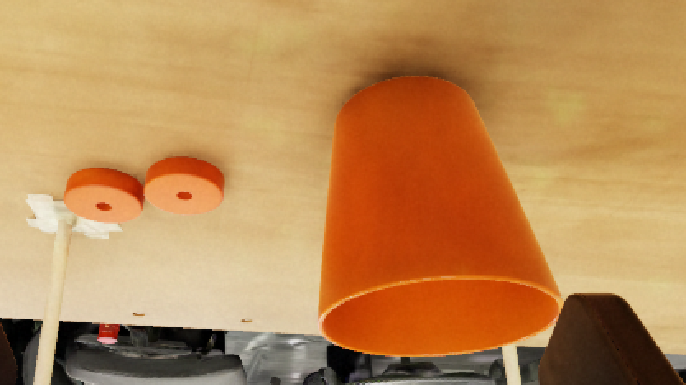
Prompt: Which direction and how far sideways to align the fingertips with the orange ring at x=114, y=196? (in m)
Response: The sideways correction needed to align the end effector with the orange ring at x=114, y=196 is 0.075 metres left.

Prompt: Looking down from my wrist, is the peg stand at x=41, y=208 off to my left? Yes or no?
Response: yes

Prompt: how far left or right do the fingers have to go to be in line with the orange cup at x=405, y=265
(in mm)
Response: The lateral offset of the orange cup at x=405, y=265 from the gripper fingertips is 36 millimetres right.

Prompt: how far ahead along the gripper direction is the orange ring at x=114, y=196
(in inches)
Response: Looking down the gripper's axis, the fingertips are behind the orange ring at x=114, y=196 by 5.3 inches.

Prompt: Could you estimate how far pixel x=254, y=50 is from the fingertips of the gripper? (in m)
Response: Pixel x=254, y=50 is located 0.117 metres from the end effector's fingertips.

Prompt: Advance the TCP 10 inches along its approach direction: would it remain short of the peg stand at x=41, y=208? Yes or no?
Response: no

